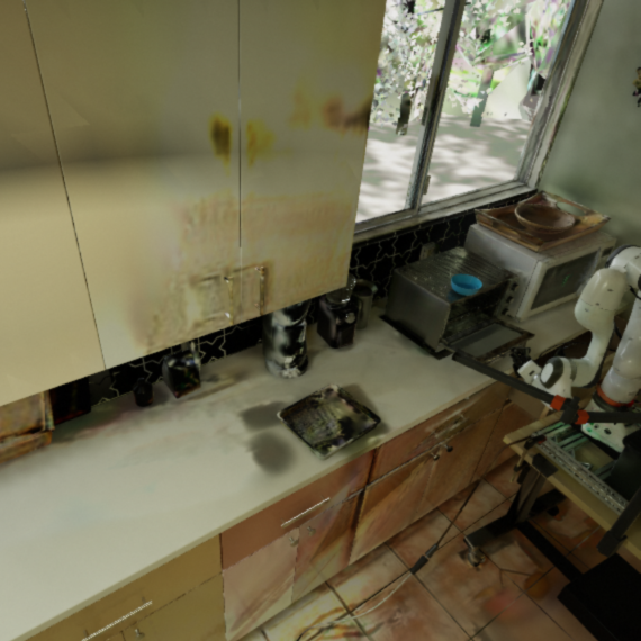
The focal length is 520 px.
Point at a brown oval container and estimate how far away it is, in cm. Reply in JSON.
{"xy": [538, 219], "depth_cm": 239.5}
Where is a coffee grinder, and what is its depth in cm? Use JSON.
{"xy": [340, 331], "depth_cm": 205.1}
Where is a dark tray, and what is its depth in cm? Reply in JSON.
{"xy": [324, 436], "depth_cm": 174.0}
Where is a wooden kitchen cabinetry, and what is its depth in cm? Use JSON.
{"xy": [466, 407], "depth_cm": 203.1}
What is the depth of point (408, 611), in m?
2.237
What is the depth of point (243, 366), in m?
2.007
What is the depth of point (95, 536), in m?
1.424
